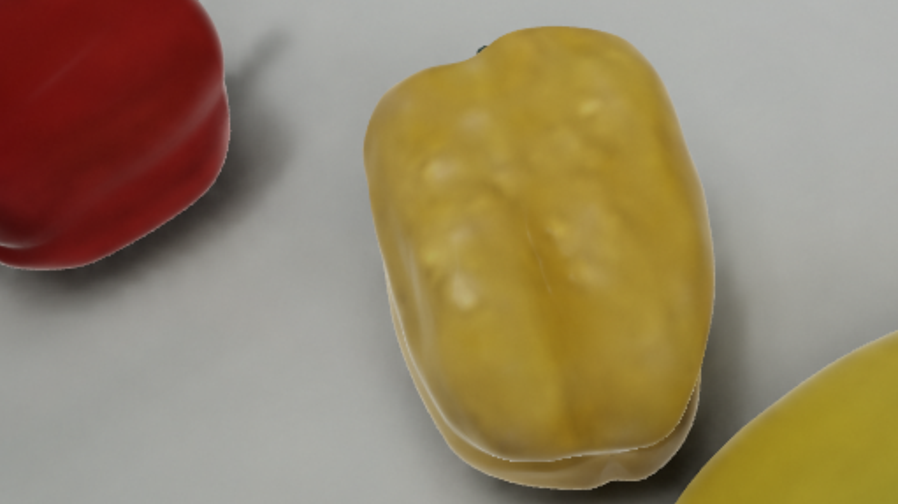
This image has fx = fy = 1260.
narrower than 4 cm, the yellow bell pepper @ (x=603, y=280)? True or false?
false
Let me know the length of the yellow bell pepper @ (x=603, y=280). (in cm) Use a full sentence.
Measured end to end, the yellow bell pepper @ (x=603, y=280) is approximately 9.4 cm.
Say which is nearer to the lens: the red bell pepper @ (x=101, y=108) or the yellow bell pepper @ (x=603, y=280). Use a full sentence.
Out of the red bell pepper @ (x=101, y=108) and the yellow bell pepper @ (x=603, y=280), closest to the camera is the yellow bell pepper.
